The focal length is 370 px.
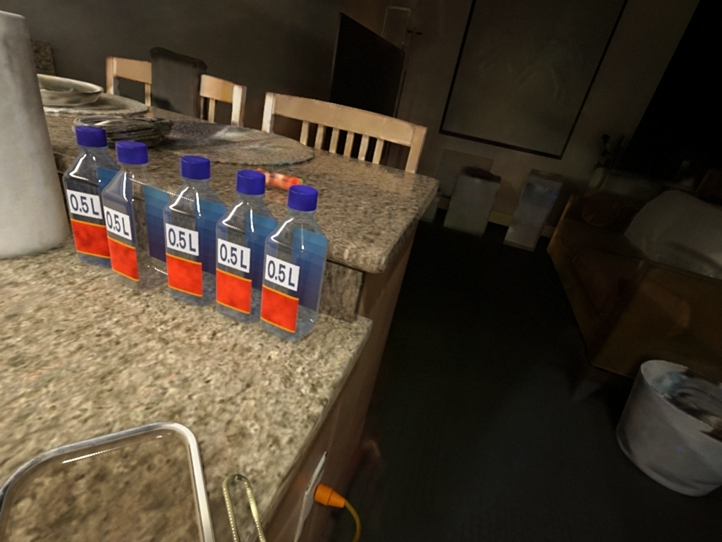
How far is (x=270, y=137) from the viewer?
0.903 metres

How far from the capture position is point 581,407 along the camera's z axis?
1.697 m

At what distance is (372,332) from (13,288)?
1.778 feet

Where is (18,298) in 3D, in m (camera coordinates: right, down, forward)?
(-0.391, 0.032, 0.420)

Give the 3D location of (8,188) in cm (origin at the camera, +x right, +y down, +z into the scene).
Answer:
(-43.7, -10.2, 45.6)

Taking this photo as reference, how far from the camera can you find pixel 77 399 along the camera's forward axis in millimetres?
322

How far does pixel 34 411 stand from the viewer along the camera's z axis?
0.305 meters

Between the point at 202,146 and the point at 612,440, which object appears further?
the point at 612,440

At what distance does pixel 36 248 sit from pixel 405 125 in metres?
0.787

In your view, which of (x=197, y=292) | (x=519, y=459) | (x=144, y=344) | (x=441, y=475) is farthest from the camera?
(x=519, y=459)

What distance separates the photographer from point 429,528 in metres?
1.107

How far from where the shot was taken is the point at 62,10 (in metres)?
1.071

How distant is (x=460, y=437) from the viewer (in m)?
1.425

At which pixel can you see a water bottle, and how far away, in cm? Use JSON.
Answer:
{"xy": [280, 307], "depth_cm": 41.6}

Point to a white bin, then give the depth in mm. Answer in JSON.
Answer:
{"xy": [661, 422], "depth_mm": 1345}

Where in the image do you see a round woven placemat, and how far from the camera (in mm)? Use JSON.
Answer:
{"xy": [196, 142], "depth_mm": 724}

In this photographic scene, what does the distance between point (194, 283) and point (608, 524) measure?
1.525 meters

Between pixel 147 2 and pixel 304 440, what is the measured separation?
1.633 metres

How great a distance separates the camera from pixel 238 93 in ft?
3.392
